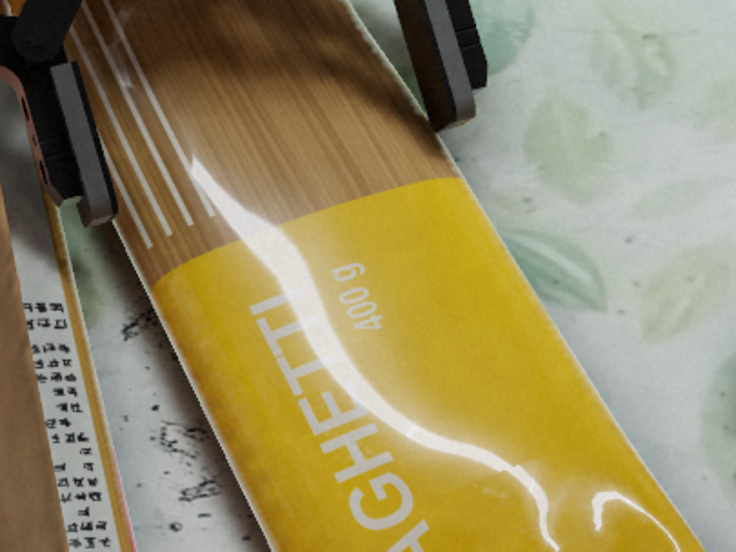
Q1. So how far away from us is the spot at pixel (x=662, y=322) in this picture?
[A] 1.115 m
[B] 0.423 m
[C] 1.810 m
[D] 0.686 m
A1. [D]

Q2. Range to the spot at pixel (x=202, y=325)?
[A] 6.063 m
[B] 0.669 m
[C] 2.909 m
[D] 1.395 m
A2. [B]

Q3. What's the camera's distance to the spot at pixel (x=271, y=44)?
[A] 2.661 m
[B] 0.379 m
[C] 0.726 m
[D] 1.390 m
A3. [C]

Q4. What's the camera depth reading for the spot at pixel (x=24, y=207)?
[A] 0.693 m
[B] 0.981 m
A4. [A]

